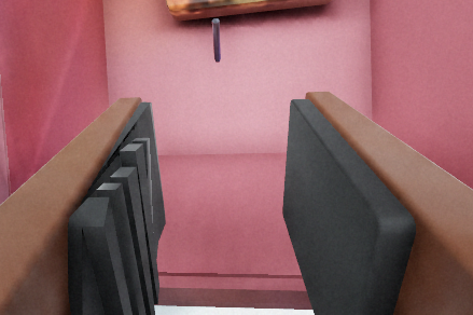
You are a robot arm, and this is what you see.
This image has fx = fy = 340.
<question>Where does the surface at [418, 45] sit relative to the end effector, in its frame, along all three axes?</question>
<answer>right: 2.4 inches, up: 0.6 inches and forward: 2.0 inches</answer>
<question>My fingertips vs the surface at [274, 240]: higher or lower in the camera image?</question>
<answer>higher</answer>
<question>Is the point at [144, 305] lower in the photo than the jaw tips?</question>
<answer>yes</answer>
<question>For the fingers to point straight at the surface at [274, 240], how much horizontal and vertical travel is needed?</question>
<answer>right: 0.6 inches and down: 1.2 inches</answer>
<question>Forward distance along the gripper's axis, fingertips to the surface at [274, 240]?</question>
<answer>0.6 inches</answer>
